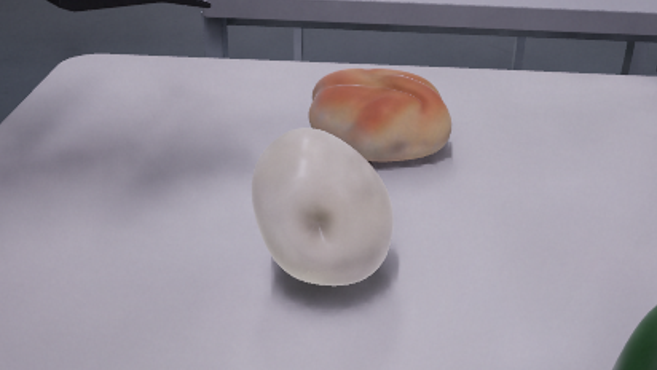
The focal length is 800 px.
- I'd like to know the width of the white pear.
a) 1.9 cm b) 4.4 cm c) 6.7 cm d) 2.9 cm
- c) 6.7 cm
- Distance of the orange bread roll from the lens?
a) 50.3 cm b) 93.2 cm
- a) 50.3 cm
